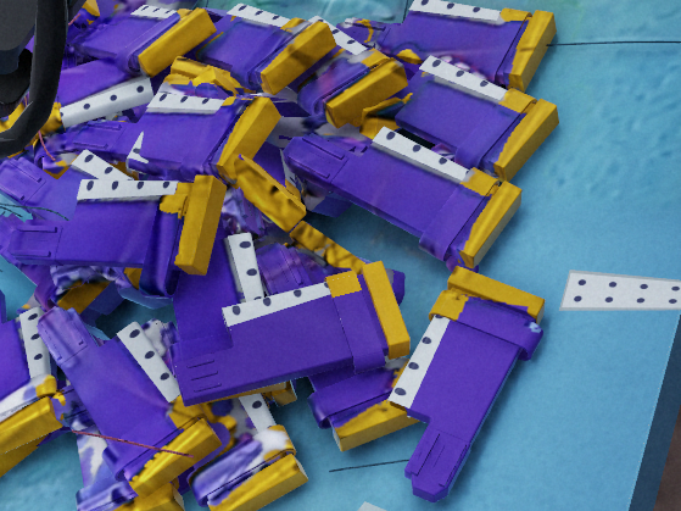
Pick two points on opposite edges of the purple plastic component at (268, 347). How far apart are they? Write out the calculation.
Actual size ≈ 8.3 cm
Endpoints: (175, 376), (399, 308)
Apparent size = √((399 − 175)² + (376 − 308)²) = 234 px
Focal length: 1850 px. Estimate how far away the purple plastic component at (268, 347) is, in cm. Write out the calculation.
Depth = focal length × actual size ÷ apparent size = 1850 × 8.3 ÷ 234 = 65.6 cm
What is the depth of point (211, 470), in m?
0.661
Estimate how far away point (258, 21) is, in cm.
76.4
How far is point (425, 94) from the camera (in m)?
0.734
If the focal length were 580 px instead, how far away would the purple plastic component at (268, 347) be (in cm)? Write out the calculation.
Depth = focal length × actual size ÷ apparent size = 580 × 8.3 ÷ 234 = 20.6 cm
